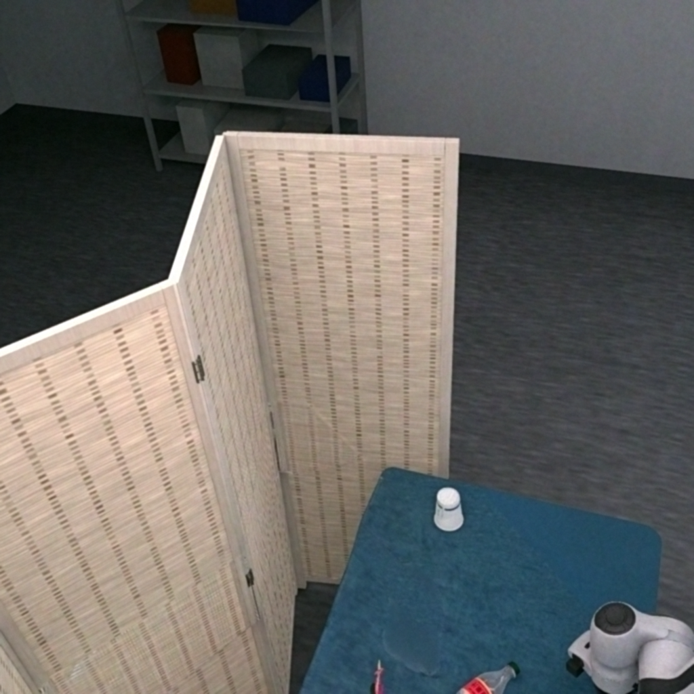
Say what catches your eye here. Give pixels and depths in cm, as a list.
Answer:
- white cup (446,503): 210.4 cm

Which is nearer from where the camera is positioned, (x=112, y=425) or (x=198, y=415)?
(x=112, y=425)

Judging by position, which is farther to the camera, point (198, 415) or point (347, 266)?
point (347, 266)

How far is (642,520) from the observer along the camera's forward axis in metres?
2.996

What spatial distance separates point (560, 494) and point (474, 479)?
323mm

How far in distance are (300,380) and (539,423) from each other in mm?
1505

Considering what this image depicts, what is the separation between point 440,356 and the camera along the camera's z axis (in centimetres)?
205.0

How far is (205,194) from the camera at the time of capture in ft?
5.142

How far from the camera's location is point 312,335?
2.080 meters

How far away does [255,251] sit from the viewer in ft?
6.355

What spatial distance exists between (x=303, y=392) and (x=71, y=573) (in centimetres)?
81.1

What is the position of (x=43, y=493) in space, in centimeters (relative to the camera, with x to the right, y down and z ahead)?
(-53.2, 25.6, 145.5)

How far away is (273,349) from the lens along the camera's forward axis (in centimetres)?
213.8

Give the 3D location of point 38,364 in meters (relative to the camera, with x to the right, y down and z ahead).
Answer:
(-0.485, 0.027, 1.306)

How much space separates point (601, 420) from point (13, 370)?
2.608m

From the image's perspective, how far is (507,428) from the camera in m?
3.368

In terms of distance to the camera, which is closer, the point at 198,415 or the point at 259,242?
the point at 198,415

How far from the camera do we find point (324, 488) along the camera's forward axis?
248.5 cm
